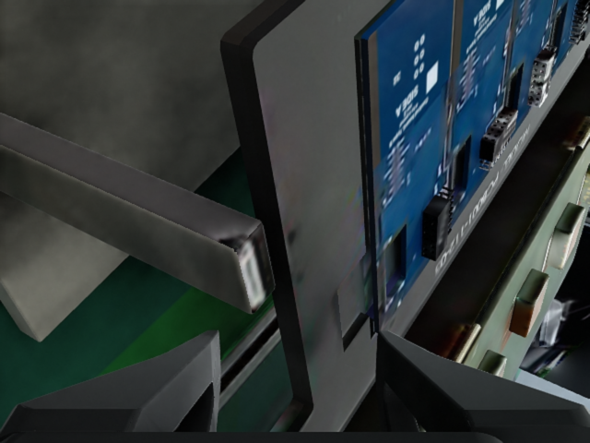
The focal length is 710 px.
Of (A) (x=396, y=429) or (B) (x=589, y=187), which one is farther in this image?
(B) (x=589, y=187)

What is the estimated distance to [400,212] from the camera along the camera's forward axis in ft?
0.66

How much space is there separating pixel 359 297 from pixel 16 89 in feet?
0.38

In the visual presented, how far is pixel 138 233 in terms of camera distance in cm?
16.4

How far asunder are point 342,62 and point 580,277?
1220 millimetres

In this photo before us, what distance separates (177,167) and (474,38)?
0.13 meters

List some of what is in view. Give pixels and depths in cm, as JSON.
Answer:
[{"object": "black connector", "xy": [500, 136], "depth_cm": 24.3}]

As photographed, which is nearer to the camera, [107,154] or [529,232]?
[107,154]

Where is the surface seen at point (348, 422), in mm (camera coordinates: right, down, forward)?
(18, 66, 233)

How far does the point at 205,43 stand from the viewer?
0.867 feet

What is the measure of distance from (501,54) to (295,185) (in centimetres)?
11.8

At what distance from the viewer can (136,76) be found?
24.0cm

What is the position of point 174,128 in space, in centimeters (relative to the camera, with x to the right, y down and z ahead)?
(-4.5, -3.5, 26.6)

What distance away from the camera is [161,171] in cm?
26.8

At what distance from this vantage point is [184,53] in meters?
0.26

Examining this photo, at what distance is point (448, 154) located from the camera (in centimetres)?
21.9

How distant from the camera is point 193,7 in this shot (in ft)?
0.83

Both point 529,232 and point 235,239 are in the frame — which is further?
point 529,232
